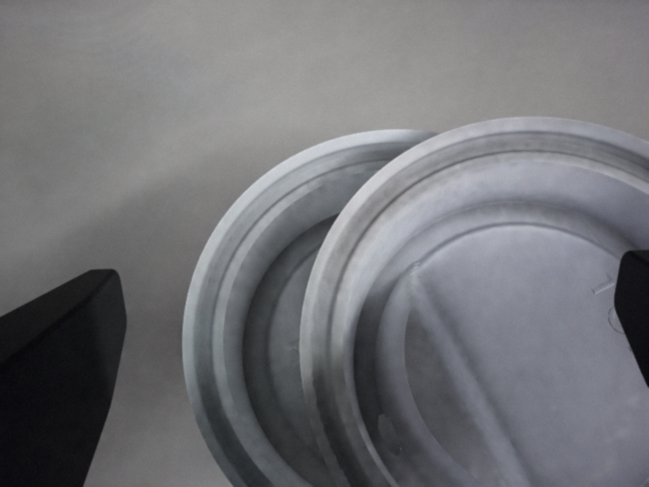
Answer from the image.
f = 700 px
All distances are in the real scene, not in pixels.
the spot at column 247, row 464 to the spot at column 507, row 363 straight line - 55 millimeters
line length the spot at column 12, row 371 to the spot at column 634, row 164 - 120 millimeters
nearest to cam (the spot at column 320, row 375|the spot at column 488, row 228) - the spot at column 320, row 375
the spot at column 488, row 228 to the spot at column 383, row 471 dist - 56 millimeters
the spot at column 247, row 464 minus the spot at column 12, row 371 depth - 63 millimeters
